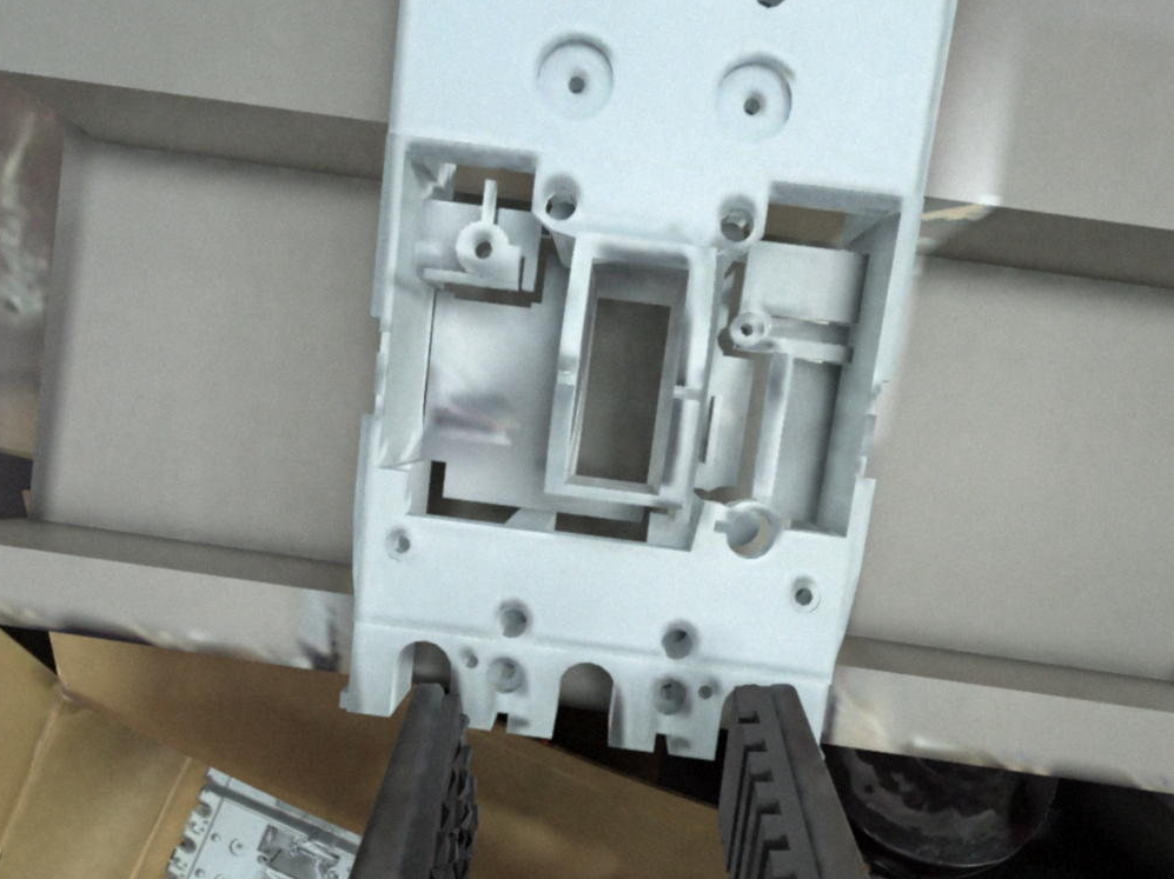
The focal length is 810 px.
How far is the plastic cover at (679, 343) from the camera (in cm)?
11.5
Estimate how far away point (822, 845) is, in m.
0.077
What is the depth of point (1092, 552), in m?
0.178
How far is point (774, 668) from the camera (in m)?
0.121
